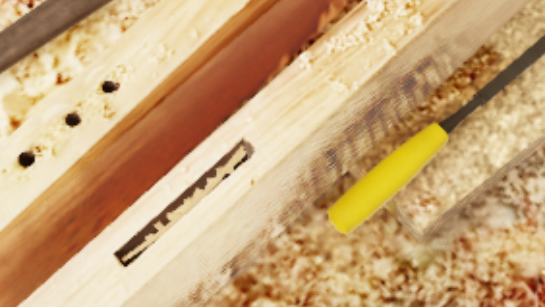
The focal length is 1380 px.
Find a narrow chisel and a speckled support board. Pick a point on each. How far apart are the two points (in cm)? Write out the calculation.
Narrow chisel: at (346, 215), depth ≈ 100.1 cm
Speckled support board: at (486, 153), depth ≈ 104.9 cm
Difference in the image plane ≈ 11.0 cm
Depth difference = 104.9 - 100.1 = 4.8 cm
Distance = √(difference in the image plane² + depth difference²) = √(11.0² + 4.8²) = 12.0 cm
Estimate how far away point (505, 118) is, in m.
1.060
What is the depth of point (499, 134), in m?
1.055
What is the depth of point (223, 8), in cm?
90.7
